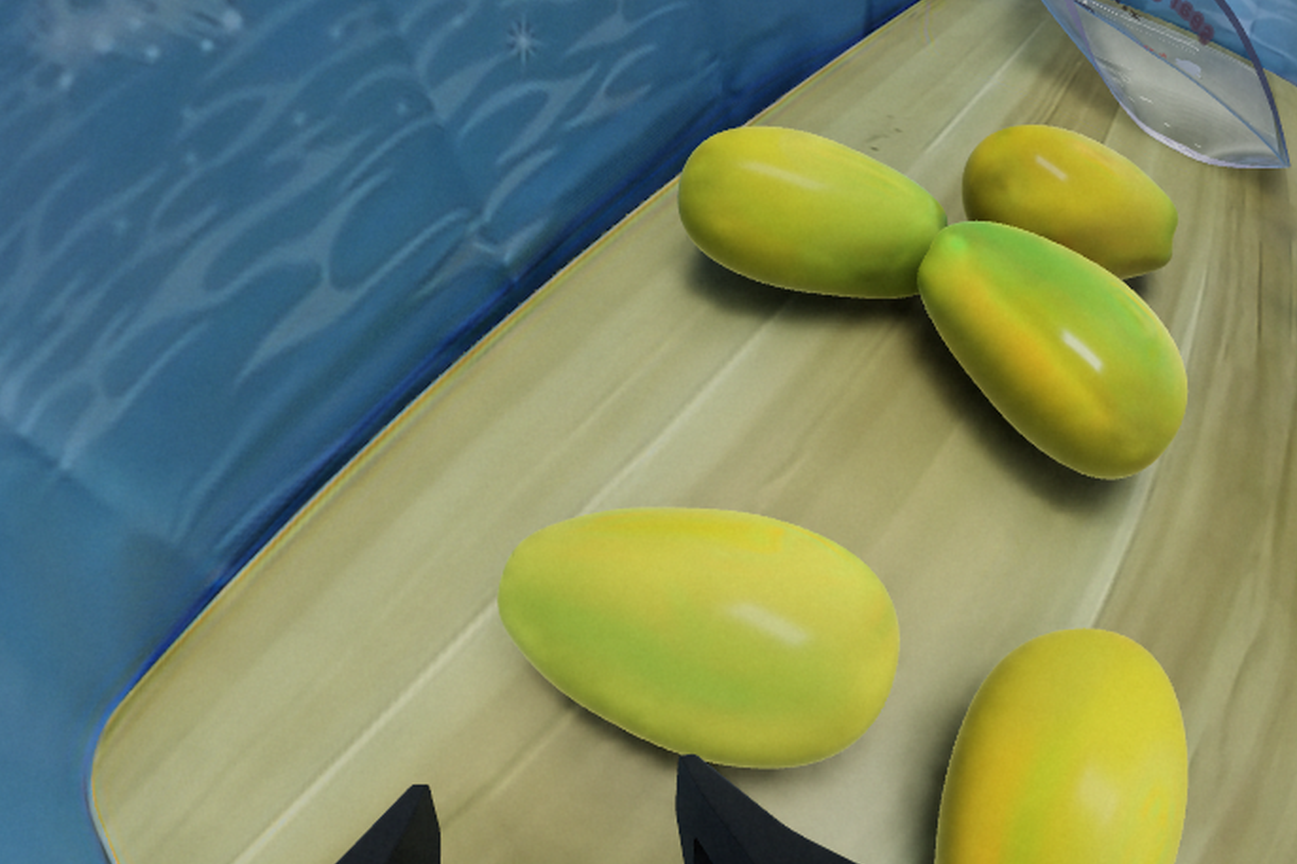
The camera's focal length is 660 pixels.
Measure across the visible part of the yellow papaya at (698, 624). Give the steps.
True size ≈ 6.2 cm
Edges: (663, 746), (731, 510)
Size in the image = √((731 - 663)² + (746 - 510)²) = 246 px
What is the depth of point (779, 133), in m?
0.225
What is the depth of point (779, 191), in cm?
22.0
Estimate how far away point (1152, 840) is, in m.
0.085
